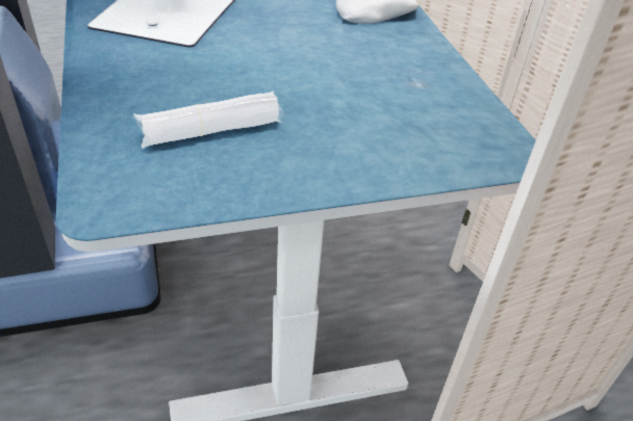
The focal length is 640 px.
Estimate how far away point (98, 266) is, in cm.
146.7
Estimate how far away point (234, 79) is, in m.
1.13
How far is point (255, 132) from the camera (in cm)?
101.6
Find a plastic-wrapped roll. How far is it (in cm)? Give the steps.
Position in the image: (217, 119)
Endpoints: (141, 130), (278, 104)
Apparent span = √((278 − 141)² + (130 − 104)²) = 139 px
Real span ≈ 21.9 cm
Distance from the camera = focal length × real span / apparent span = 640 × 21.9 / 139 = 100.8 cm
